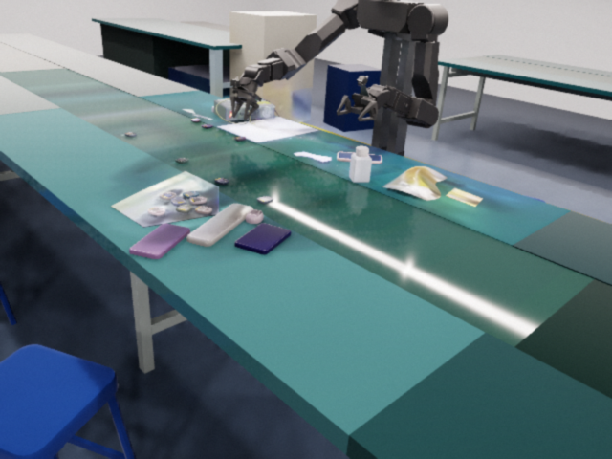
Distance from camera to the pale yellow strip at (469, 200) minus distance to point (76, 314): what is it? -0.59 m.
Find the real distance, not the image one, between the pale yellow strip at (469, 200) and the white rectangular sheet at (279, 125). 0.95 m.
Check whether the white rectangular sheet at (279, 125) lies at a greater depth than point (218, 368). Yep.
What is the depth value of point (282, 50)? 2.21 m.
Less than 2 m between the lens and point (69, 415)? Yep.
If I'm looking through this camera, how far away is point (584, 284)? 1.17 m.
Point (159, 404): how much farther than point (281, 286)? 0.68 m.
